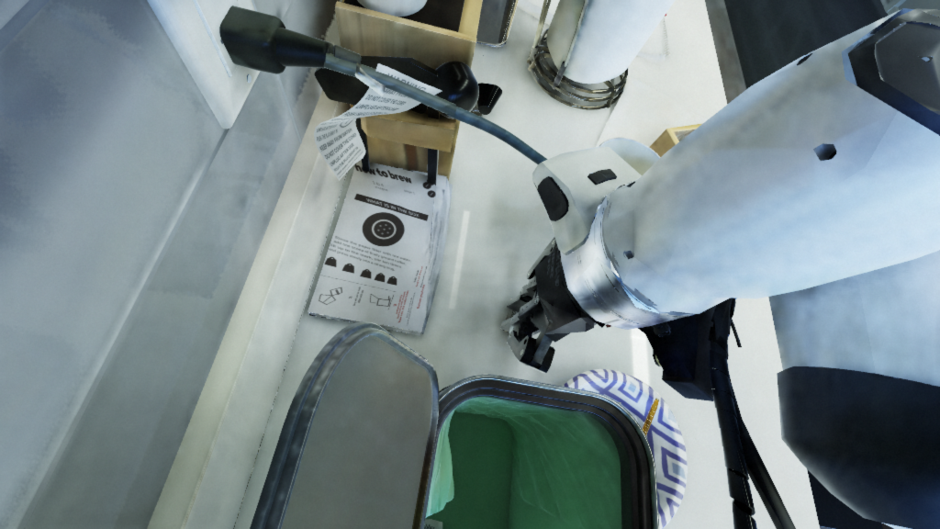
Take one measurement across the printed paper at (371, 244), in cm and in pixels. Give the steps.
True size: about 12.9 cm
Edges: (332, 237), (443, 258)
Apparent size = sqrt((443 - 332)^2 + (258 - 237)^2) = 113 px
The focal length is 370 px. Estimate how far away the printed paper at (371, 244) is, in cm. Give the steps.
Distance from the camera = focal length * true size / apparent size = 370 * 12.9 / 113 = 42.2 cm
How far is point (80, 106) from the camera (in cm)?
13.8
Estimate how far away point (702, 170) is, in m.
0.151
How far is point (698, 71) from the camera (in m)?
0.678
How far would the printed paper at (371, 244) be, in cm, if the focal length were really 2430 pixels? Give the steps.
Distance from the camera = focal length * true size / apparent size = 2430 * 12.9 / 113 = 277.4 cm
